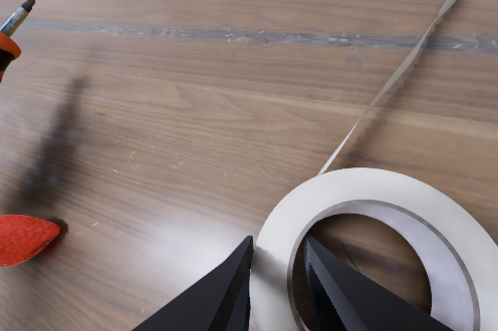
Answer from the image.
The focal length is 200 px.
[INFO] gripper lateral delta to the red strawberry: left: 8.2 inches
